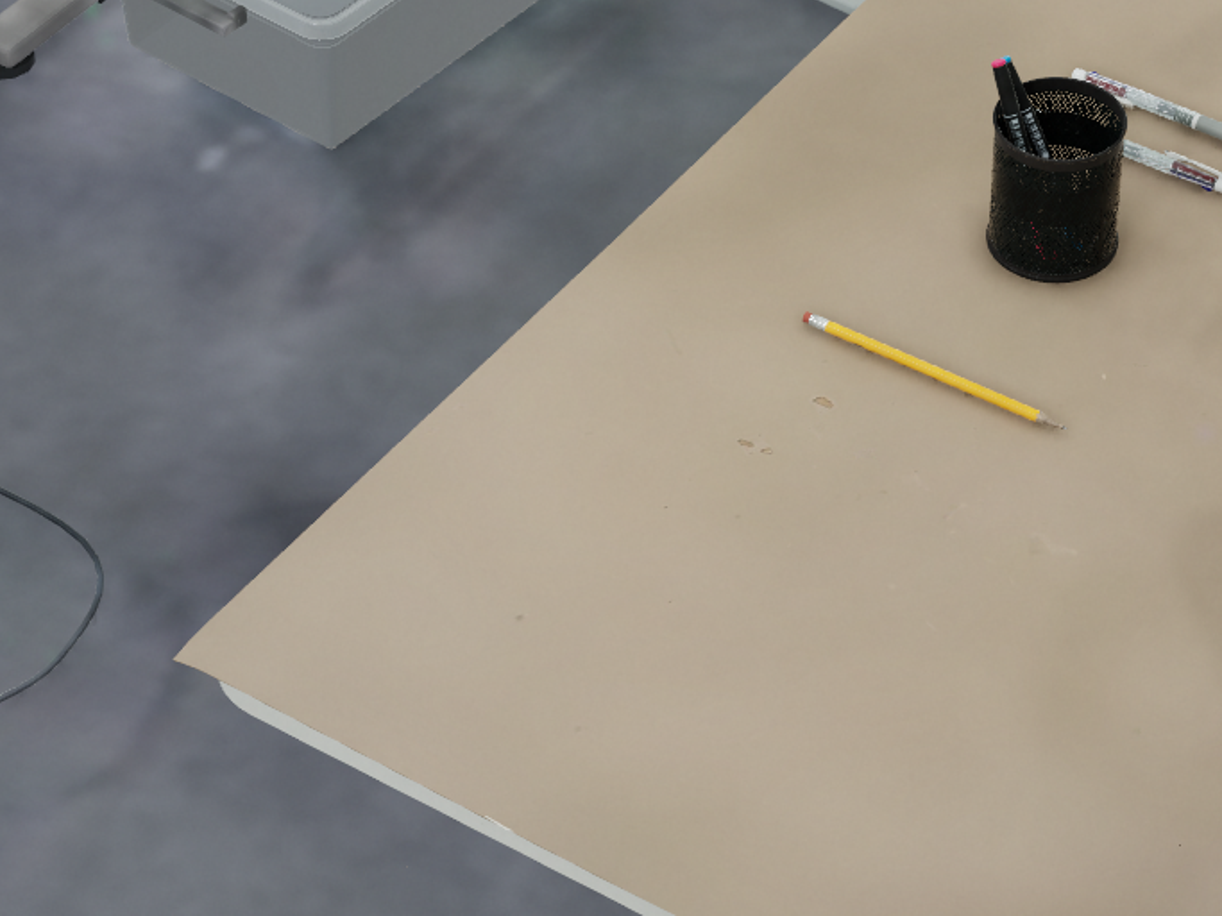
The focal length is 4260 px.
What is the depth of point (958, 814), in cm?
229.0
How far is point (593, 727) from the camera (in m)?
2.334
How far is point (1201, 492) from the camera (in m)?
2.489
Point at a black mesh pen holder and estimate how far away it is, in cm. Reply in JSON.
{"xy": [1069, 208], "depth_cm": 259.4}
